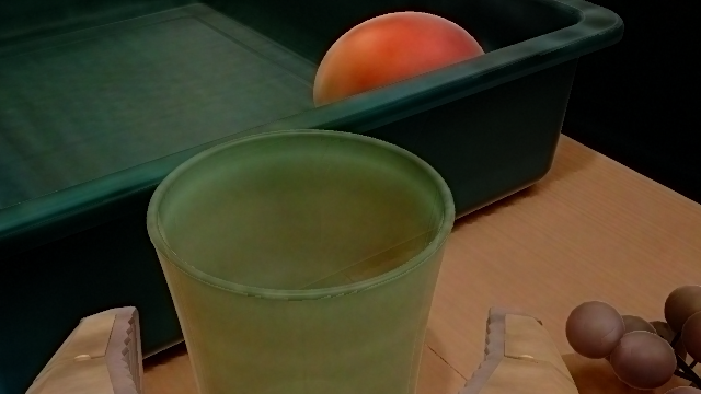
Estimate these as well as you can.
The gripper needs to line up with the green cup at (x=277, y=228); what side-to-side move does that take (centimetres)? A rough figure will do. 1 centimetre to the left
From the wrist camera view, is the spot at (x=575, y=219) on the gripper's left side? Nope
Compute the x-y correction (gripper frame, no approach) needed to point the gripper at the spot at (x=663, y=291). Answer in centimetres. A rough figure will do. 12 centimetres to the right and 2 centimetres down
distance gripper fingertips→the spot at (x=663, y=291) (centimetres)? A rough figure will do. 15 centimetres
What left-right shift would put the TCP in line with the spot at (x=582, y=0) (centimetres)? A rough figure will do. 10 centimetres to the right
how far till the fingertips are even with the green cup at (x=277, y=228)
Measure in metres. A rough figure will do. 0.02 metres
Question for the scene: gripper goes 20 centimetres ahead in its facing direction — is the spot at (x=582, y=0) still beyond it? Nope
